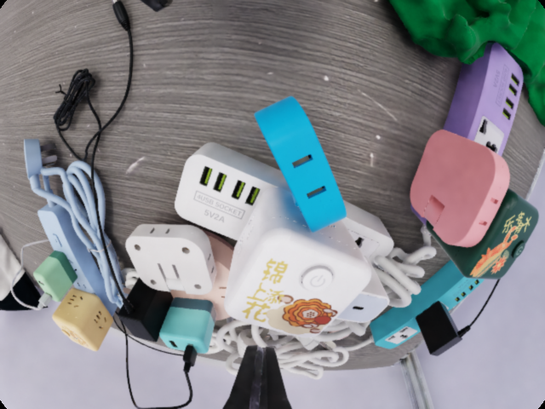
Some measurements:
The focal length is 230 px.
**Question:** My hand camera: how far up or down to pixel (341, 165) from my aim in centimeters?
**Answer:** 7.3 up

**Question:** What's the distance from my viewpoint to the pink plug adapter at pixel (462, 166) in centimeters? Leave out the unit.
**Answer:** 9.4

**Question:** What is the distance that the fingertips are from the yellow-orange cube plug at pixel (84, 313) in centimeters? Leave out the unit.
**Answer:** 24.5

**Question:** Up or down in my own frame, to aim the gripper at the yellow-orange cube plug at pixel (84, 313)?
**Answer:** down

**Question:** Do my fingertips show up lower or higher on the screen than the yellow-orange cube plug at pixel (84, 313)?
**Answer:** lower

